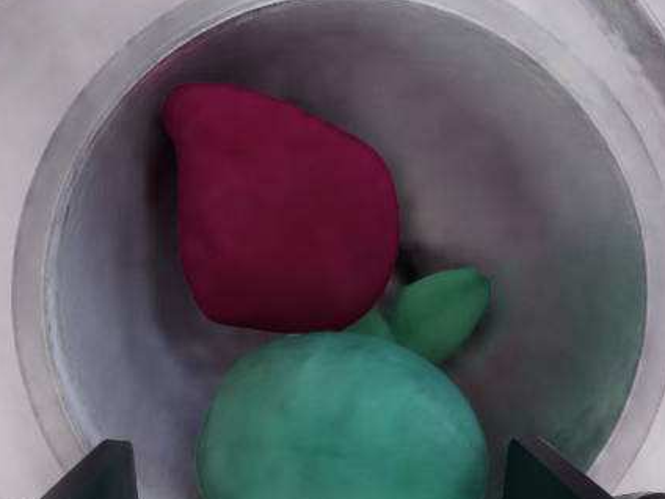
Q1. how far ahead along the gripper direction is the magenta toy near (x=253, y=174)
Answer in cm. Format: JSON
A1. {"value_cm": 1.2}

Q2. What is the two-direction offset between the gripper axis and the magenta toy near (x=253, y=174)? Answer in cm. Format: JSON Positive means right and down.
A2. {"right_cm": -1.6, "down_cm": -6.6}

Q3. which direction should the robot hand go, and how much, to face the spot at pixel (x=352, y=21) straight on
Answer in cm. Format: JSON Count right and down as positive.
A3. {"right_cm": 0.8, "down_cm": -10.8}

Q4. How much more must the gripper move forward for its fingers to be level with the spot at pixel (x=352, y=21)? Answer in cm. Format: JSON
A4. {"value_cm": 2.1}

